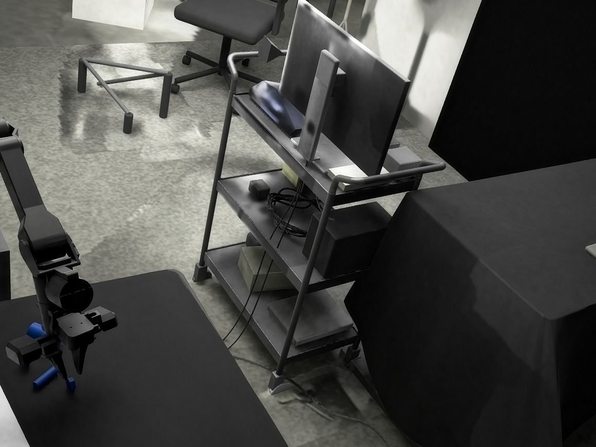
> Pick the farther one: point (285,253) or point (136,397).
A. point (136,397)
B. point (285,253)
B
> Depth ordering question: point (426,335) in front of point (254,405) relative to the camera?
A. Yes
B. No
B
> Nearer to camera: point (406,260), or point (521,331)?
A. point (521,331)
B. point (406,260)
A
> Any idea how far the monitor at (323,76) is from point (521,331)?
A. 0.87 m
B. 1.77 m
A
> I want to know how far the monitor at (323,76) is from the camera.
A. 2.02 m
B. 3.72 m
A
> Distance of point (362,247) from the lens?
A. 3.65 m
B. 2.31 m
B
